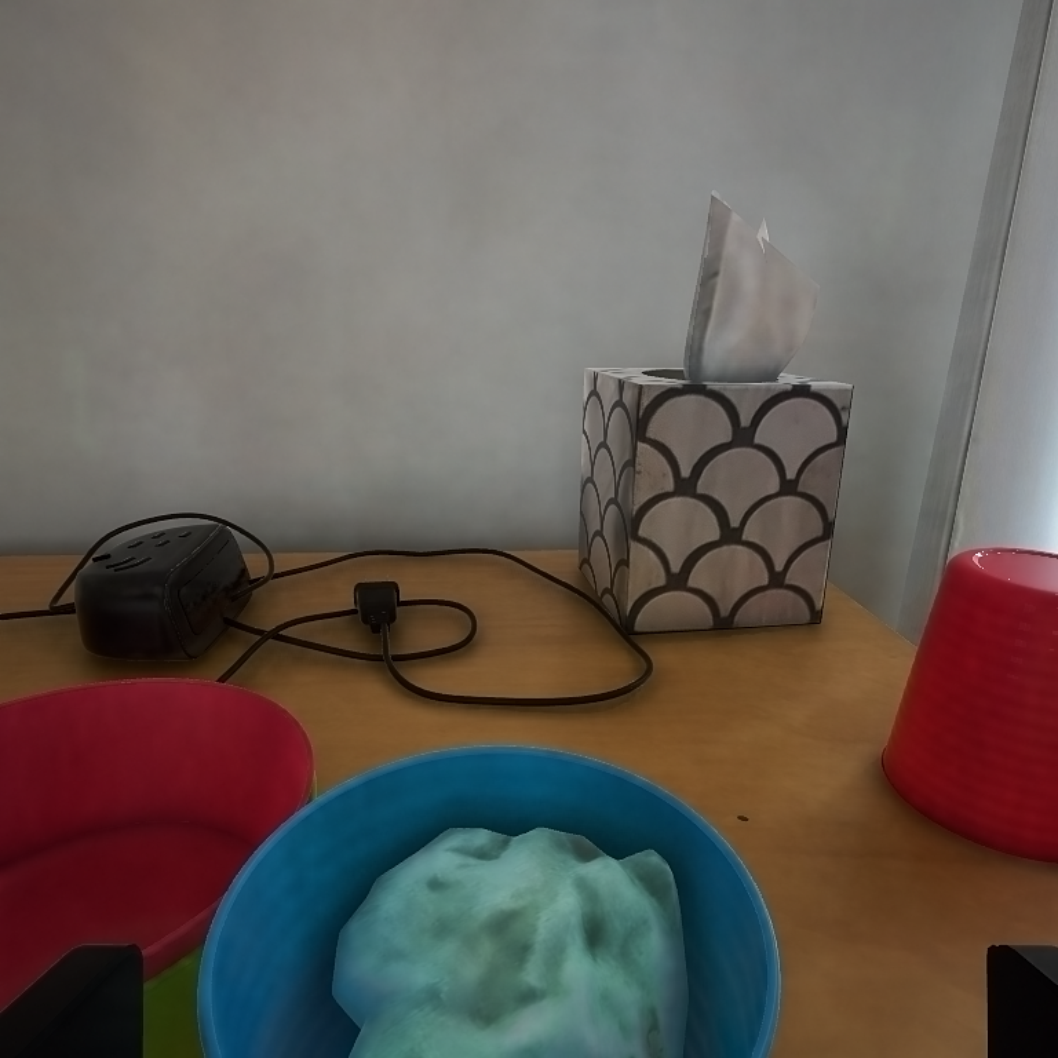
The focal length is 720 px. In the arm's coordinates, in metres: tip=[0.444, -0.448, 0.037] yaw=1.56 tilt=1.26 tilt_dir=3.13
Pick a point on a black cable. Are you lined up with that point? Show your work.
Black cable: at (379, 615)
Where the gripper would land if it went straight down: below the image
Gap right in the image ≈ -0.080 m
Gap up in the image ≈ 0.271 m
Image right, in the arm's axes = (cos(yaw), sin(yaw)) = (cos(1.56), sin(1.56)) = (0.011, 1.000)
Image up, in the arm's axes = (-sin(yaw), cos(yaw)) = (-1.000, 0.011)
Move = gap right × image right + gap up × image up = -0.080 × (0.011, 1.000) + 0.271 × (-1.000, 0.011) = (-0.272, -0.077) m
Goal = tip + move = (0.444, -0.448) + (-0.272, -0.077) = (0.172, -0.525) m
Length of the move = √((-0.272)² + (-0.077)²) = 0.283 m
Lined up (within 0.02 m)? 0.283 ≥ 0.02, so no
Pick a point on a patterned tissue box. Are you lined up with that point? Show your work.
Patterned tissue box: at (681, 458)
Where the gripper would land if it went straight down: below the image
Gap right in the image ≈ 0.071 m
Gap up in the image ≈ 0.282 m
Image right, in the arm's axes = (cos(yaw), sin(yaw)) = (cos(1.56), sin(1.56)) = (0.011, 1.000)
Image up, in the arm's axes = (-sin(yaw), cos(yaw)) = (-1.000, 0.011)
Move = gap right × image right + gap up × image up = 0.071 × (0.011, 1.000) + 0.282 × (-1.000, 0.011) = (-0.281, 0.074) m
Goal = tip + move = (0.444, -0.448) + (-0.281, 0.074) = (0.163, -0.374) m
Length of the move = √((-0.281)² + 0.074²) = 0.291 m
Lined up (within 0.02 m)? 0.291 ≥ 0.02, so no
